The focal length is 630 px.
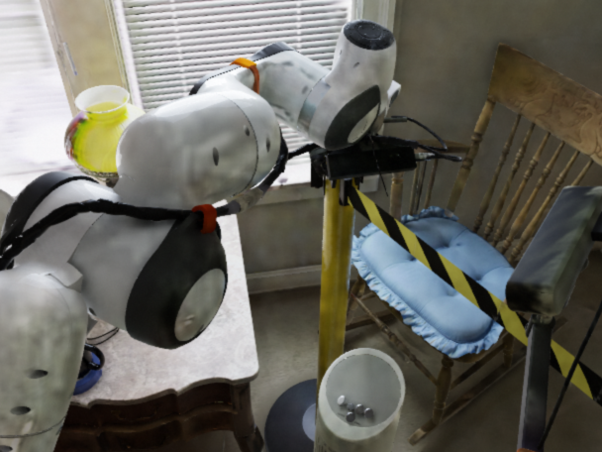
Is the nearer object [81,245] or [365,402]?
[81,245]

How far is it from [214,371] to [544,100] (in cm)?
109.8

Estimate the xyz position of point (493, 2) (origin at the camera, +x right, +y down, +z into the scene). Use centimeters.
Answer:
(51.4, -59.6, 166.5)

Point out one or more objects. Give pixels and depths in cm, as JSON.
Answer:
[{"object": "wooden chair", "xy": [580, 129], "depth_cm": 160.8}, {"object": "tower fan", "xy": [360, 448], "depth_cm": 108.9}]

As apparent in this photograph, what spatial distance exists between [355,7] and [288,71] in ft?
2.90

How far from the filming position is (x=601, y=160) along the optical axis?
1565 millimetres

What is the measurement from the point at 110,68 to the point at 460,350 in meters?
1.12

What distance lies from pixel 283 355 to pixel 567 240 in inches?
62.70

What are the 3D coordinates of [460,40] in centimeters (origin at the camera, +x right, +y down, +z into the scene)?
(44.1, -51.2, 172.4)

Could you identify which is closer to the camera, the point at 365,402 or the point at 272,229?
the point at 365,402

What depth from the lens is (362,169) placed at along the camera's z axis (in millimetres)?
935

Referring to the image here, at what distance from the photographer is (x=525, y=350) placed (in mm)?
2018

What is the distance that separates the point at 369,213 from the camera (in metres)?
1.12

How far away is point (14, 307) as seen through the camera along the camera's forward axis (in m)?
0.47

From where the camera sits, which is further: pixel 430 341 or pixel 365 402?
pixel 430 341

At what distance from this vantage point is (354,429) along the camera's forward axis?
42.58 inches

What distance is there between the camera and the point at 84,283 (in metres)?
0.53

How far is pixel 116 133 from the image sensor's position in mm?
1321
